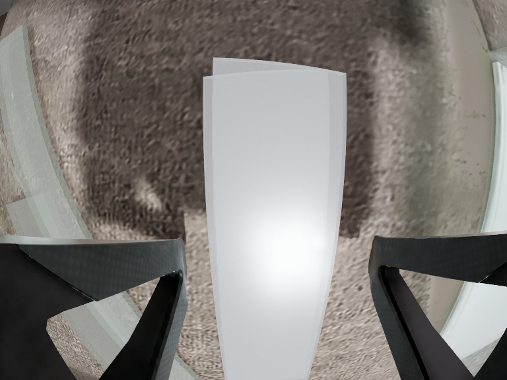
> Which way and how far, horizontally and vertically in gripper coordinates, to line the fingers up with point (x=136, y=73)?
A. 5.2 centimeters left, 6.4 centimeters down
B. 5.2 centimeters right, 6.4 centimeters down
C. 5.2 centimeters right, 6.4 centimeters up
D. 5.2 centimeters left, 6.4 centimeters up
D
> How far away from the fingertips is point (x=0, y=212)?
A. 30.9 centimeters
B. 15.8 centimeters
B
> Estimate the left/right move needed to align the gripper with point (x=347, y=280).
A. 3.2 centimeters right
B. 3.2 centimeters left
A
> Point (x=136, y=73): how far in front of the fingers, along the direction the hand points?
1.4 centimeters.
